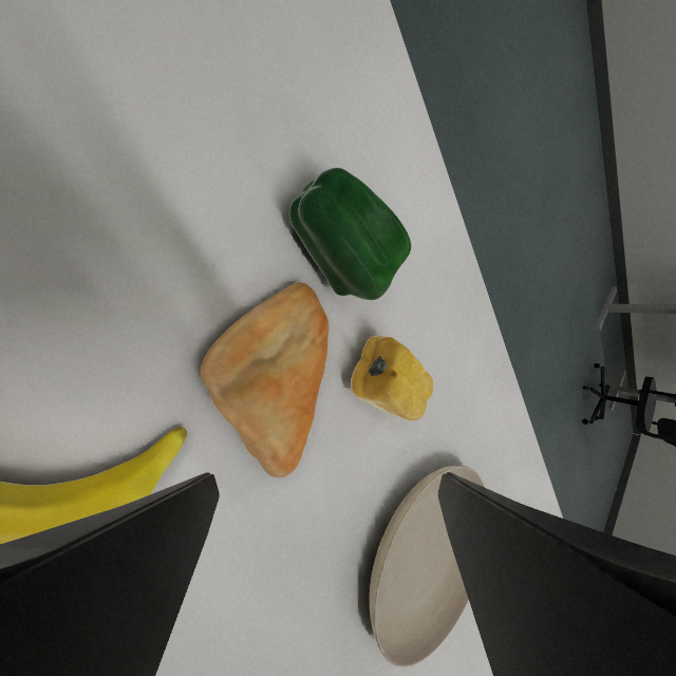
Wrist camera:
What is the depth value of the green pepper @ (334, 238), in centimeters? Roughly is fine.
Approximately 24 cm
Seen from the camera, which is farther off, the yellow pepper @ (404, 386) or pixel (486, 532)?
The yellow pepper @ (404, 386)
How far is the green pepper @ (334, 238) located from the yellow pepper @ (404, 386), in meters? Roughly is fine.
Approximately 0.14 m
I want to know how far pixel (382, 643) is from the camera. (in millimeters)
Approximately 376 mm
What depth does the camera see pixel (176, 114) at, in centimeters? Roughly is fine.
Approximately 22 cm
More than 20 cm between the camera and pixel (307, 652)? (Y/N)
Y
